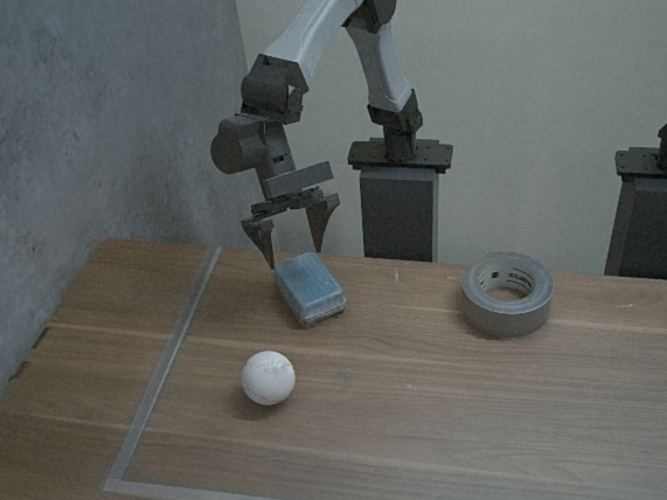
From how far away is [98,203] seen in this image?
1418 mm

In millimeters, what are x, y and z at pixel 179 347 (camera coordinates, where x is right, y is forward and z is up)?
(-235, 1219, -149)

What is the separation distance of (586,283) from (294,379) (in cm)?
49.1

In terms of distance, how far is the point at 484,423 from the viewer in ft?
3.517

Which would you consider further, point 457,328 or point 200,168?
point 200,168

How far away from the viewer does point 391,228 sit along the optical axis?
1590mm

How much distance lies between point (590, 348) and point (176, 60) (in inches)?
40.92

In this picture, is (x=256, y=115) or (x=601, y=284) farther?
(x=601, y=284)

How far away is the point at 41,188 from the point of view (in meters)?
1.244

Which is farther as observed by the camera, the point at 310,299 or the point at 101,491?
the point at 310,299

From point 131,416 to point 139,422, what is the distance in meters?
0.018

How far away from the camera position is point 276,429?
1090 millimetres

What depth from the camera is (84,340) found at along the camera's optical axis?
4.085 feet

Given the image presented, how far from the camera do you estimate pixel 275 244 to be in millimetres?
2484

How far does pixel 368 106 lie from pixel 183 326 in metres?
0.518

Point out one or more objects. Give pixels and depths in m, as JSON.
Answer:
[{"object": "white baseball", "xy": [276, 372], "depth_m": 1.079}, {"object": "grey tape", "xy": [521, 268], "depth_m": 1.228}, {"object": "blue box", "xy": [335, 310], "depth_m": 1.231}]

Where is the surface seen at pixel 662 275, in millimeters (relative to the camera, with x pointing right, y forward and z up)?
(633, 1544, -48)

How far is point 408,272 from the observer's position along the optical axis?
130.9 centimetres
